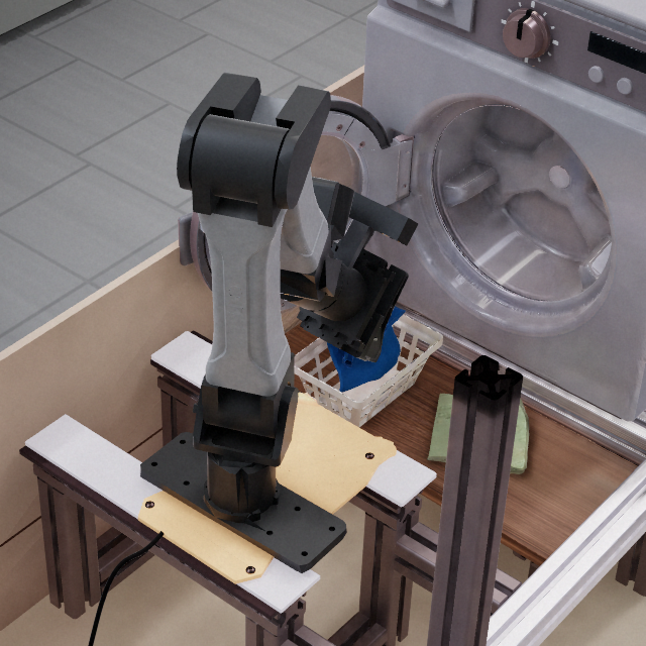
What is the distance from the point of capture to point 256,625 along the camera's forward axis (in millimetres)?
1525

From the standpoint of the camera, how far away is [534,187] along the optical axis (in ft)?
6.050

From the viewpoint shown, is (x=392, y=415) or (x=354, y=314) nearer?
(x=354, y=314)

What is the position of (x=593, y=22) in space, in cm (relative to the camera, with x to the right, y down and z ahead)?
(25.2, -28.0, 157.5)

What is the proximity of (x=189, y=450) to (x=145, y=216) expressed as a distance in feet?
6.703

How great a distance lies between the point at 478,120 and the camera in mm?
1854

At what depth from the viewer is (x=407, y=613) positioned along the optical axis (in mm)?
1729

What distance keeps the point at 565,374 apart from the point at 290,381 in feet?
1.341

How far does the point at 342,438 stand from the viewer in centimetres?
163.9

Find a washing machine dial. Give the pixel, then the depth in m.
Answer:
(532, 39), 1.606 m

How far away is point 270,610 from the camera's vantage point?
1478 mm

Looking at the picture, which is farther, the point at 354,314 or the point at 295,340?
the point at 295,340

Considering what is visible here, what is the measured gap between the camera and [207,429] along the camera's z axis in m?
1.520

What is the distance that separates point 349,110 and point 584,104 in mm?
249

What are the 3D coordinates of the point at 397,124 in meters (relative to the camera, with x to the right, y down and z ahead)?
(0.078, -0.209, 1.783)

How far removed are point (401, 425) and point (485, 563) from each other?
422mm

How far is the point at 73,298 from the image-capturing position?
3.374 m

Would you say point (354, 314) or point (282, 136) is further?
point (354, 314)
